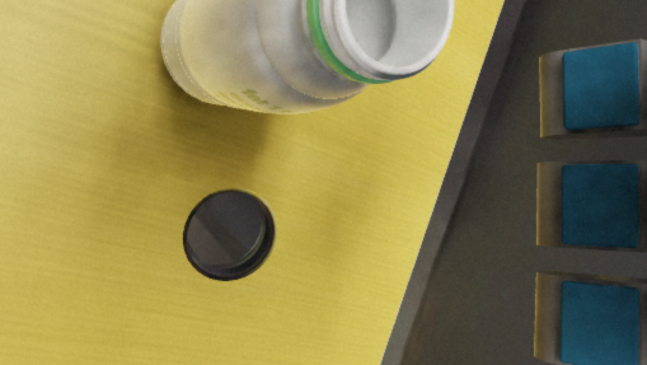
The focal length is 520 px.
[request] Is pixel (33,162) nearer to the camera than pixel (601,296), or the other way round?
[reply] Pixel (601,296).
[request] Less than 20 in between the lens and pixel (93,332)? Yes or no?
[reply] Yes.
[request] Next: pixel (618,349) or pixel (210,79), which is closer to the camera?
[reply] Pixel (618,349).
